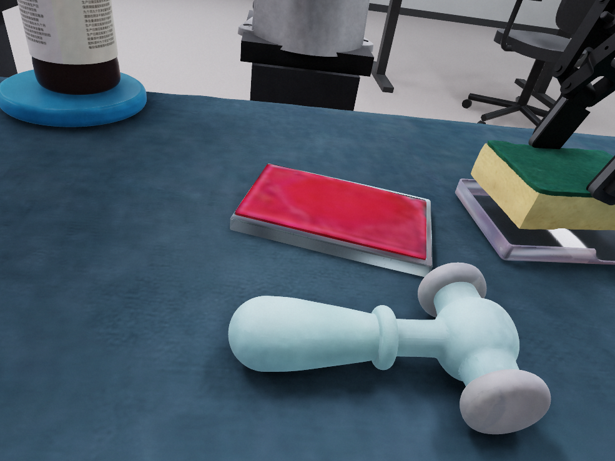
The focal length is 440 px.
Work out how far the red flat case near column 289, row 196 is from the camera's viewpoint.
[1] 44 cm
[2] 29 cm
Answer:
[2] 29 cm
How far is it from the red flat case near column 289, row 196 over to the toy hammer near column 466, row 324?
[1] 76 cm
[2] 14 cm
[3] 44 cm
[4] 25 cm
Answer:
[2] 14 cm
For the blue disc near column 39, row 105 and pixel column 328, row 306, whose distance to the camera is larger?
[1] pixel column 328, row 306
[2] the blue disc near column 39, row 105
Answer:
[2] the blue disc near column 39, row 105
What's the z-distance of pixel column 137, row 90 from the camera?
[1] 19 cm
[2] 39 cm
Answer:
[2] 39 cm
Quick one: depth of the toy hammer near column 466, row 324?
[1] 9 cm
[2] 18 cm
Answer:
[2] 18 cm
